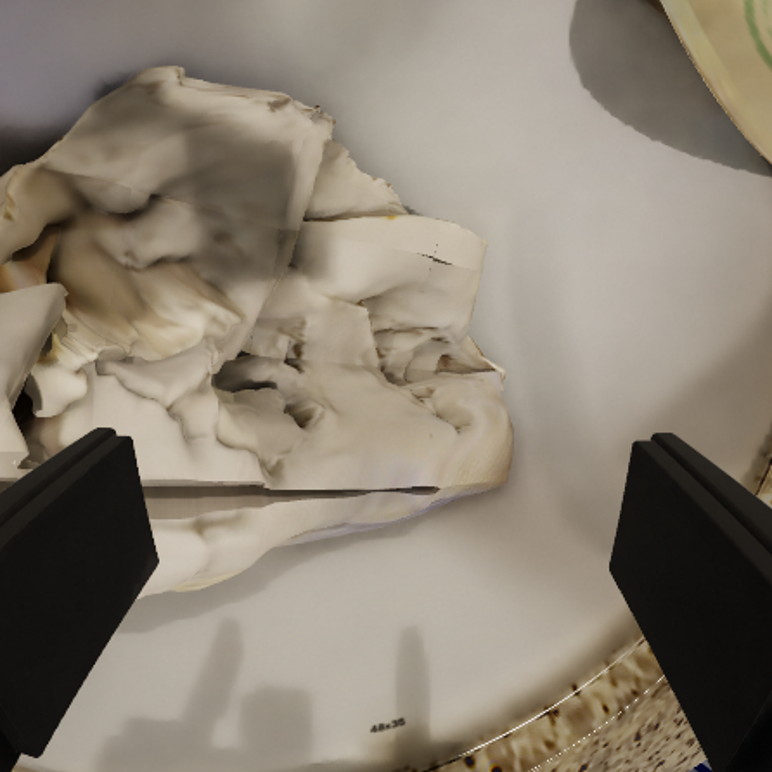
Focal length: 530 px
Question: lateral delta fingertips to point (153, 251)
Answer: 3.9 inches to the left

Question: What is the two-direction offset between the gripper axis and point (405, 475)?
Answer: 0.1 inches to the right and 2.4 inches down

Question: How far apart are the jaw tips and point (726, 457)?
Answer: around 8.8 inches

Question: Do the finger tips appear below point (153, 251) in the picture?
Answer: yes

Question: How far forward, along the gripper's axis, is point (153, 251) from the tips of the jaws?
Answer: around 5.3 inches

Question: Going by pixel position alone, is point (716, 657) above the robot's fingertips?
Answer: no

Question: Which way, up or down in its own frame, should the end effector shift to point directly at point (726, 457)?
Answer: down

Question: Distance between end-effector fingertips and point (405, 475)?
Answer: around 6.0 inches

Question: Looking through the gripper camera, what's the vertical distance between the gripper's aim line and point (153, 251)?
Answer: 1.5 inches up

